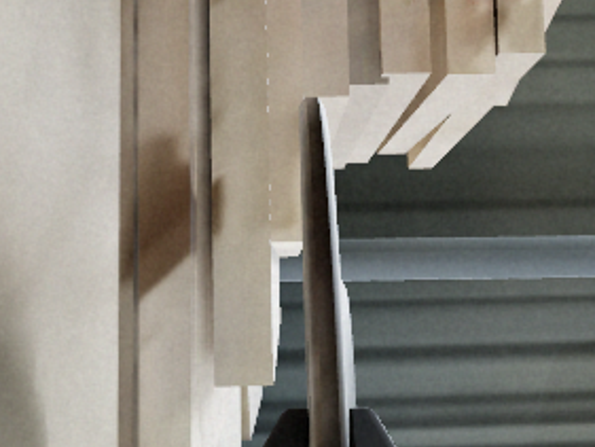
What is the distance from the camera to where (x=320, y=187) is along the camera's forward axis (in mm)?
108

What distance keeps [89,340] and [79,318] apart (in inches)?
0.40

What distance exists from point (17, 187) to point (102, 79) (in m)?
0.07

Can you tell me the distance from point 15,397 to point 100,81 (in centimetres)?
8.9

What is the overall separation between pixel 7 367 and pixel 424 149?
39.3cm

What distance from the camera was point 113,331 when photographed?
0.711 ft

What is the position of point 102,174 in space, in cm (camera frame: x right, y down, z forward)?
(-4.8, -1.2, 20.8)

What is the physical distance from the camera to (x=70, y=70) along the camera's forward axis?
18.2 centimetres

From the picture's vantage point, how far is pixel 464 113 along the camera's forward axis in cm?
41.8

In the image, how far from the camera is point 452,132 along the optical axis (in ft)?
1.51

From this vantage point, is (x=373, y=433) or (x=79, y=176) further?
(x=79, y=176)

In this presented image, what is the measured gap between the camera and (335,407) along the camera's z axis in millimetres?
95

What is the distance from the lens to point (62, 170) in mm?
175

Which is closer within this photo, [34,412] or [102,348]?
[34,412]

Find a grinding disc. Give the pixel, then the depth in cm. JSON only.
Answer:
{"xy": [316, 221], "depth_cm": 10.5}

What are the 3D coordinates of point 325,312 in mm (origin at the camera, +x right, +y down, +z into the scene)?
(3, 10, 99)

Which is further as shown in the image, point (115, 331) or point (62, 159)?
point (115, 331)

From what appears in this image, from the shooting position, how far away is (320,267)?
10.1 cm
